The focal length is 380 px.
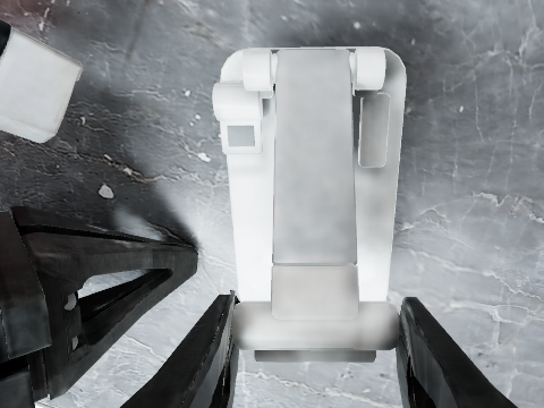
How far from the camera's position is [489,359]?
8.29 inches

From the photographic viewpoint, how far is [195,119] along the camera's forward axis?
0.622 ft

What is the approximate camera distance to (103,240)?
169 millimetres

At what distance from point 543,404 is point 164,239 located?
0.797 ft

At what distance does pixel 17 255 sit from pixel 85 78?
0.095m

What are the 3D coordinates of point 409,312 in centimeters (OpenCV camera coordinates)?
(3.4, 2.7, 9.1)

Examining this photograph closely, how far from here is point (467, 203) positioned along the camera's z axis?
0.187m

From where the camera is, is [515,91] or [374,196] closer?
[374,196]

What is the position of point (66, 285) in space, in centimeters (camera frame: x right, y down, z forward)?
(-7.7, 3.0, 14.9)

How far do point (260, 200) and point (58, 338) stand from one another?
9.5cm

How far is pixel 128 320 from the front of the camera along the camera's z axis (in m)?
0.183

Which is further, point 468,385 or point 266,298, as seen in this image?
point 266,298

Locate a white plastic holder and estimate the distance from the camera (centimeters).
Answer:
(309, 103), 11.4 centimeters

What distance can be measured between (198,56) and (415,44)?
0.101 meters

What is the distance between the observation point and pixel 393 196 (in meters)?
0.144

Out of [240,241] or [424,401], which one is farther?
[240,241]

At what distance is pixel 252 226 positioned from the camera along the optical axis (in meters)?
0.154

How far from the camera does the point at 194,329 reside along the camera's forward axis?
86 mm
